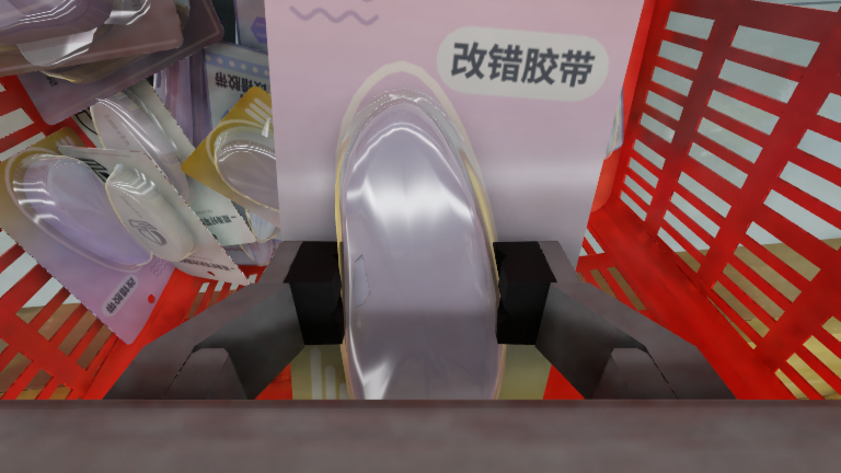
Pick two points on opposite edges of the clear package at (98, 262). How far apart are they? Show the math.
True size ~ 13.2 cm
Edges: (17, 152), (144, 324)
Apparent size = sqrt((144 - 17)**2 + (324 - 152)**2) = 214 px
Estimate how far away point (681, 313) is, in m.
0.251
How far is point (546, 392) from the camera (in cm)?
22.9
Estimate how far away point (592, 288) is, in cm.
7.0
